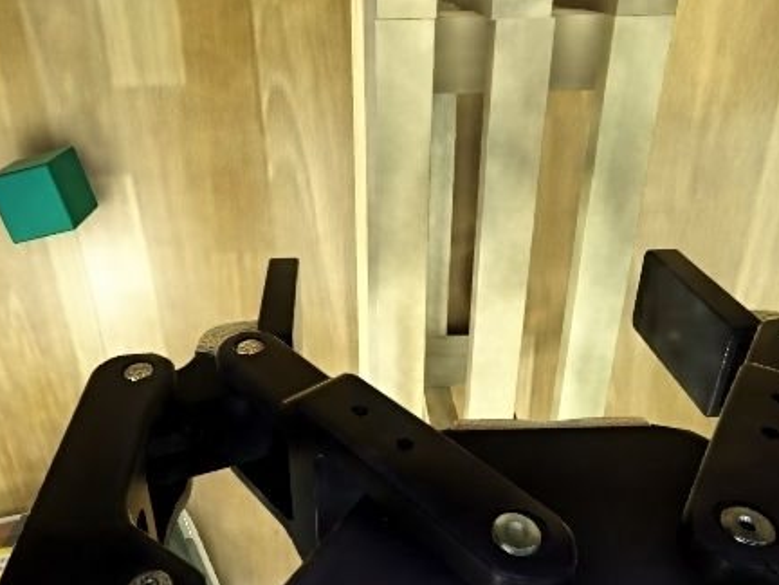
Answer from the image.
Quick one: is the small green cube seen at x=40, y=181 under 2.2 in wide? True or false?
True
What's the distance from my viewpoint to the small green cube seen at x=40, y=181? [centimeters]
Roughly 23 cm
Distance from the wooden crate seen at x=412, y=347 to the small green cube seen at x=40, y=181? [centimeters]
Roughly 15 cm
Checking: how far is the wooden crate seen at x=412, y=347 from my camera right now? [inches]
Roughly 6 in
